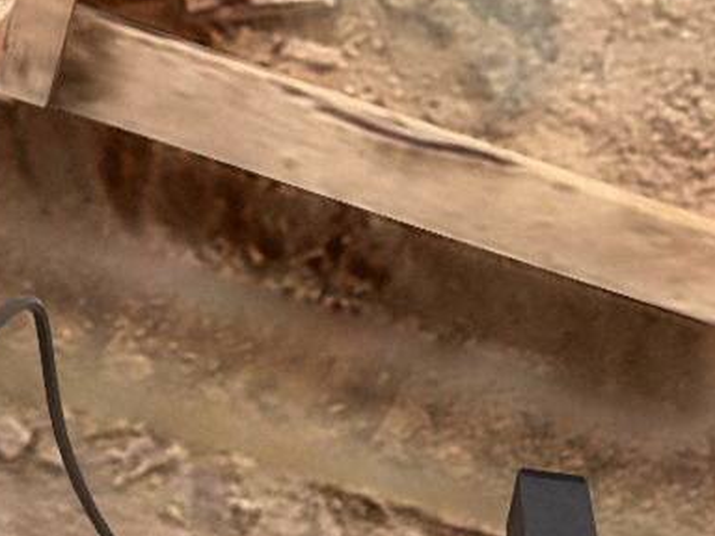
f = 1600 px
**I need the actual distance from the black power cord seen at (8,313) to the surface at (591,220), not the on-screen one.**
Around 12.3 inches

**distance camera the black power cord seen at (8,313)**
Around 31.4 inches

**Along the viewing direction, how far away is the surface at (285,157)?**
Around 33.7 inches

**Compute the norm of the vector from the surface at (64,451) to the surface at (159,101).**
Around 9.3 inches

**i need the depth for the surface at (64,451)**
Around 37.7 inches

